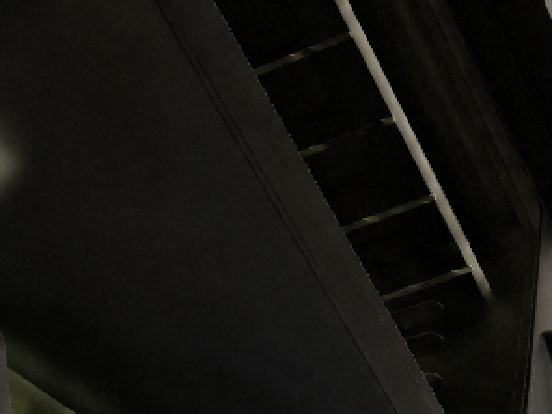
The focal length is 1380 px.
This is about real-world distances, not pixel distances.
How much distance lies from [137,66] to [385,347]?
0.294ft

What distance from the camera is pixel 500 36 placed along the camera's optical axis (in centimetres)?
45.0

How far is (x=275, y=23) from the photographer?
448mm

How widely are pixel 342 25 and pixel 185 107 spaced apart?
17.8cm

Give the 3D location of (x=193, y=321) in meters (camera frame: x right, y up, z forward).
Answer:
(-0.018, -0.025, 0.303)

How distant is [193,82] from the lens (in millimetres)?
273

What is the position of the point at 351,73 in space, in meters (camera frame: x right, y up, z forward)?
(0.025, 0.043, 0.454)

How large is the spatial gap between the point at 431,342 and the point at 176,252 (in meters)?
0.161

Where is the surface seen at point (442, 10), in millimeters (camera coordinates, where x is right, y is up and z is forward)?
(52, 62, 438)

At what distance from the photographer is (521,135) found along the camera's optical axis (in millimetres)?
467

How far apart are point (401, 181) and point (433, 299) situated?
0.042 meters

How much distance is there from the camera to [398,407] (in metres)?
0.311

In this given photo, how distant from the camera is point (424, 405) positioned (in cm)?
32.5

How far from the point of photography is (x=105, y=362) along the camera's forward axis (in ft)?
1.021

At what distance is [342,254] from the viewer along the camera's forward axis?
12.15 inches

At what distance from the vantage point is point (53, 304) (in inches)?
11.98
